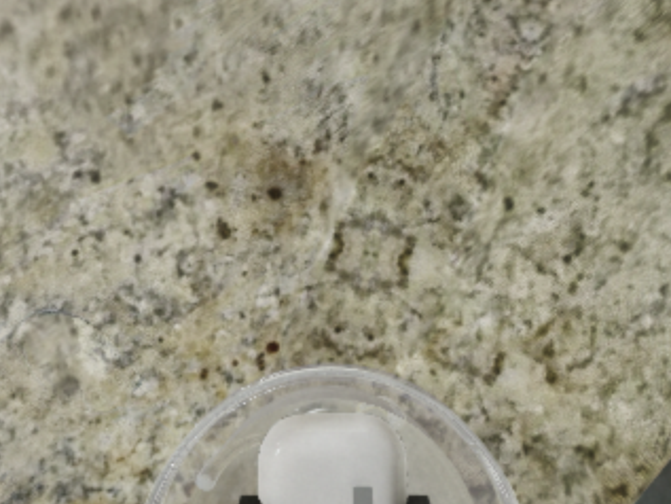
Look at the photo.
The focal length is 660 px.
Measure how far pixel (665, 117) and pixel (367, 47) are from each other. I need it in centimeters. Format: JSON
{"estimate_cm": 18.6}
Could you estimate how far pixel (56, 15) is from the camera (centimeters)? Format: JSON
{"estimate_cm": 40.2}
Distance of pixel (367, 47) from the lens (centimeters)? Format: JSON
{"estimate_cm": 40.2}
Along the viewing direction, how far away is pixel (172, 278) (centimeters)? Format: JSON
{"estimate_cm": 37.9}
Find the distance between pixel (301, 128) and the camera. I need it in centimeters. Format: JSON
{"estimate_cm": 39.4}
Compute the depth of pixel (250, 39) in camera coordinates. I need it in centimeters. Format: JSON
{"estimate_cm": 40.2}
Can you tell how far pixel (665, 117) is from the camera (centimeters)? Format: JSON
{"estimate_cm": 39.8}
